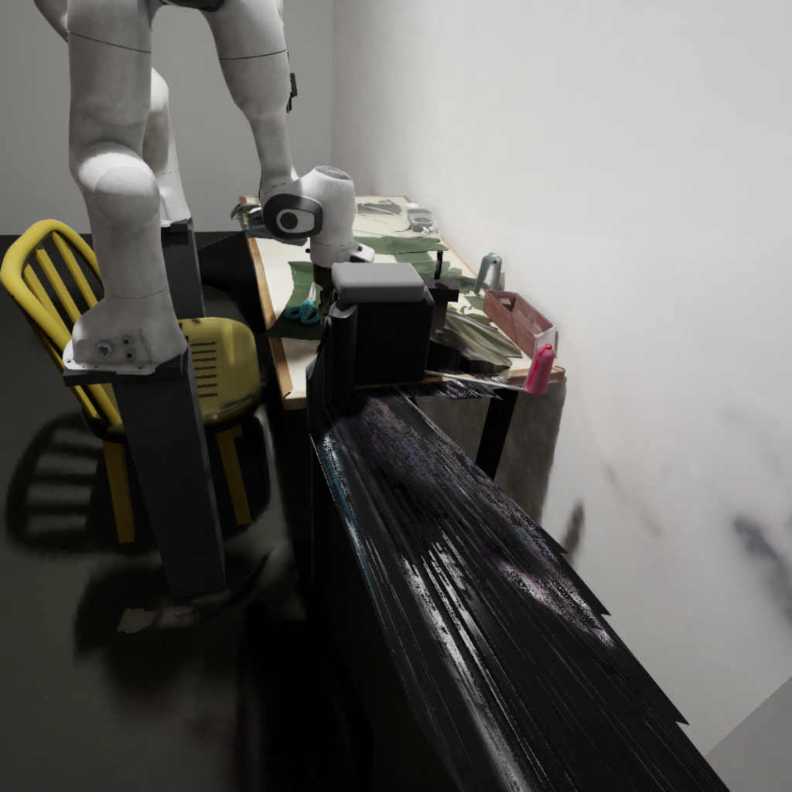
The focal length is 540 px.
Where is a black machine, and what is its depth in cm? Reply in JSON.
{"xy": [382, 318], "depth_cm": 99.2}
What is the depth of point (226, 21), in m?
0.81
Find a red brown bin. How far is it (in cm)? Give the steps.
Pixel: (506, 309)
Opposite edges: (505, 334), (533, 305)
Size in the image = √((533 − 505)² + (334 − 305)²) = 40 px
Real size ≈ 9.5 cm
Distance = focal length × real size / size in the image = 540 × 9.5 / 40 = 128.2 cm
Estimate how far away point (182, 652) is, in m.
1.37
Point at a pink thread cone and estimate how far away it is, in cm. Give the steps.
Pixel: (540, 363)
Opposite edges: (532, 395), (549, 344)
Size in the image = √((549 − 532)² + (395 − 344)²) = 54 px
Real size ≈ 10.4 cm
Distance = focal length × real size / size in the image = 540 × 10.4 / 54 = 104.0 cm
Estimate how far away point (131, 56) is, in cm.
77.9
